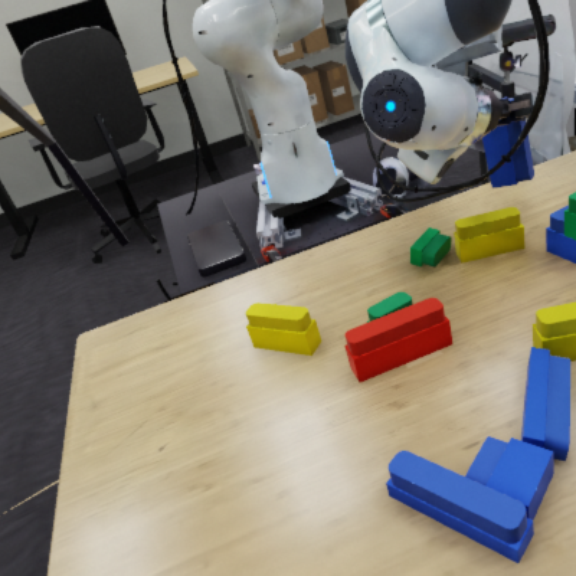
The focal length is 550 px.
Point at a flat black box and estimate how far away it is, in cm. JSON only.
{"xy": [218, 252], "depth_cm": 113.3}
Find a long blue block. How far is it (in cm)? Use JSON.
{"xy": [537, 431], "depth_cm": 51.4}
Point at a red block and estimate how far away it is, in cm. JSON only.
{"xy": [375, 350], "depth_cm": 65.6}
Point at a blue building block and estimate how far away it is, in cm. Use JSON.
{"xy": [503, 516], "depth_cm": 44.5}
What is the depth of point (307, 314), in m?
0.722
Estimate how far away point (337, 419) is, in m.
0.631
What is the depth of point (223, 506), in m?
0.569
